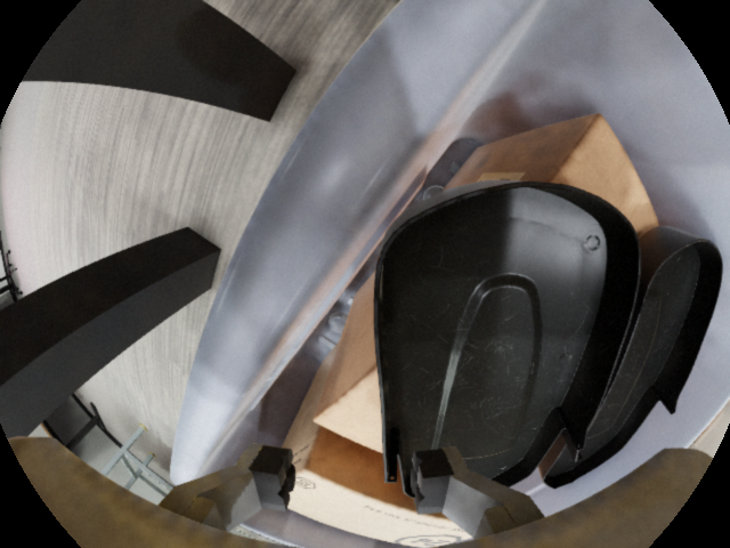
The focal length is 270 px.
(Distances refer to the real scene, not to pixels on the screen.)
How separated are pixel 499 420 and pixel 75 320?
1.948 ft

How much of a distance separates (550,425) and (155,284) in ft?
2.165

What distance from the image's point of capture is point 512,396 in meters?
0.167

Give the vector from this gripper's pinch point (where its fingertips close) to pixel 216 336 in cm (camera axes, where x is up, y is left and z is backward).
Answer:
(4.5, 4.8, -0.5)

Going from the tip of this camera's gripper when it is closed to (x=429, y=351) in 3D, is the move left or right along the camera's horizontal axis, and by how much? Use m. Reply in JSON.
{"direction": "right", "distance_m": 0.042}

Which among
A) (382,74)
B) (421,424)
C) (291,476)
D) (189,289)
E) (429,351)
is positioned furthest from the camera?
(189,289)

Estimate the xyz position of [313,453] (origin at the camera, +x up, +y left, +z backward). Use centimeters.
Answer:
(-16.4, 4.7, -20.7)

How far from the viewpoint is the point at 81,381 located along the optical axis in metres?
0.276

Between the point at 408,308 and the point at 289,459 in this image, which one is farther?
the point at 408,308

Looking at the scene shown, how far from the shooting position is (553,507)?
7.92 inches

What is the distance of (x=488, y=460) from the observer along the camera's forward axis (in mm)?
206

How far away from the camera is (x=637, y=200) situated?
108mm

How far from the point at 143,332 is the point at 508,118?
0.747 m

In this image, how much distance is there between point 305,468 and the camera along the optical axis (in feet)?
0.627

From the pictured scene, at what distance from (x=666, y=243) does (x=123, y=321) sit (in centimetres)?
71.7

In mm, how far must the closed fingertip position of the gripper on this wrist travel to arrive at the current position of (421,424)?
121

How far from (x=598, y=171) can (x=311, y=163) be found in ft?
0.519

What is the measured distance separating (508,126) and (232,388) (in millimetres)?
325

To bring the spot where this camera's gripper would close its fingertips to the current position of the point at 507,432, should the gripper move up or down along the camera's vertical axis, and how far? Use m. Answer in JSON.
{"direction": "down", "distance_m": 0.069}

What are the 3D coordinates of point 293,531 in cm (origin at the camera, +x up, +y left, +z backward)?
(-33.5, 9.3, -23.2)

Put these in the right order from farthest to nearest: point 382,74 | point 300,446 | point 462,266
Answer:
1. point 300,446
2. point 462,266
3. point 382,74

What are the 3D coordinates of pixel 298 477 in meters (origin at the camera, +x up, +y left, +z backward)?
(-0.189, 0.062, -0.197)

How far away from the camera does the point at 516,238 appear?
0.126 meters

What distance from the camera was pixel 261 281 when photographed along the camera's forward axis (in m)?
0.073

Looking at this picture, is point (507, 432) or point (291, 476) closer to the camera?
point (291, 476)

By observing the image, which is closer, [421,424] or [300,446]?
[421,424]

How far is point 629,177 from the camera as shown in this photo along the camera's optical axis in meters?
0.104
